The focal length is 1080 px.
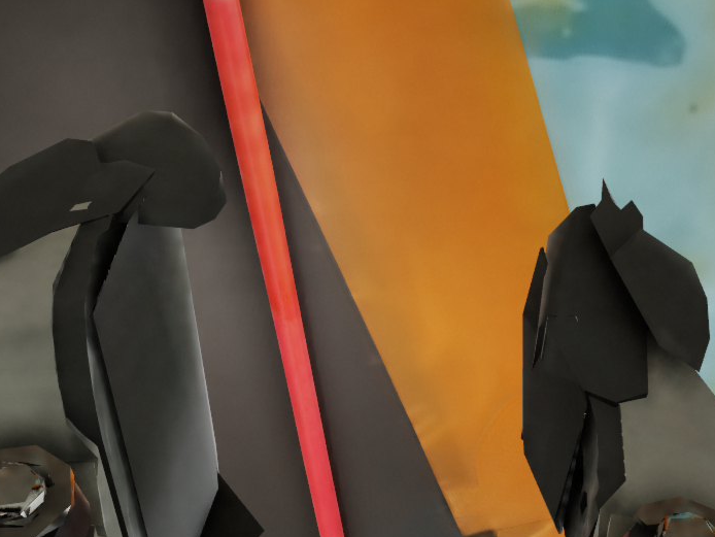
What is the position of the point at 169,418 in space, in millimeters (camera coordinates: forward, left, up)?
(108, 19, -15)

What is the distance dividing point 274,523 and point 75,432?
0.22 m

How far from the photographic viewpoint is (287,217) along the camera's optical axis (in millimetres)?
231

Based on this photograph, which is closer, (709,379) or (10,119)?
(10,119)

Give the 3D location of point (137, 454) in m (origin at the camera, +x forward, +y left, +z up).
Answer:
(0.100, 0.020, -0.017)

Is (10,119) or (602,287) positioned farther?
(10,119)

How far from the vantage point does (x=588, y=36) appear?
20.5cm

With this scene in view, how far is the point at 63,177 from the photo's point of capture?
0.09 meters

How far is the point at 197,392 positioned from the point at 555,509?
39 millimetres

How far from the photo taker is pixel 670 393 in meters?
0.10

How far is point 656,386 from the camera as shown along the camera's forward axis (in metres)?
0.10

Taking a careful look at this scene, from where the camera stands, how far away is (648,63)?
0.685 feet

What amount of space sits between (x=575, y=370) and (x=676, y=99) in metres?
0.12

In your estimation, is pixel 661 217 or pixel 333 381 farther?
pixel 333 381

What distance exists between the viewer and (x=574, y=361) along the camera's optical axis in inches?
4.20

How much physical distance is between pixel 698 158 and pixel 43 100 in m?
0.13

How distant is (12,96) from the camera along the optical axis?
0.21m
